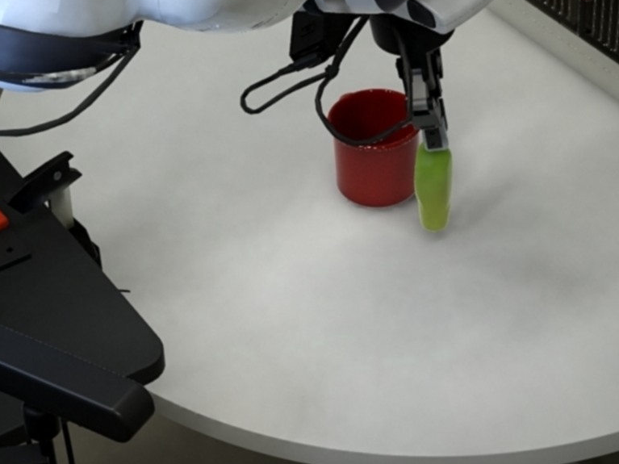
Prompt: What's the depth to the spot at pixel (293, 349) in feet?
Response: Around 6.8 ft.

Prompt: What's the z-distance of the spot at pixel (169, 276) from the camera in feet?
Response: The spot at pixel (169, 276) sits about 7.1 ft away.

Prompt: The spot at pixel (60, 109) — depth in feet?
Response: Depth: 7.8 ft.

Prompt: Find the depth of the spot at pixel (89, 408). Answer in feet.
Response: About 4.7 ft.

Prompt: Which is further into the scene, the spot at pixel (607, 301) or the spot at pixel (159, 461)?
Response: It would be the spot at pixel (159, 461).

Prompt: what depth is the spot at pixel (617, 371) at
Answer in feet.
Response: I'd say 6.7 ft.

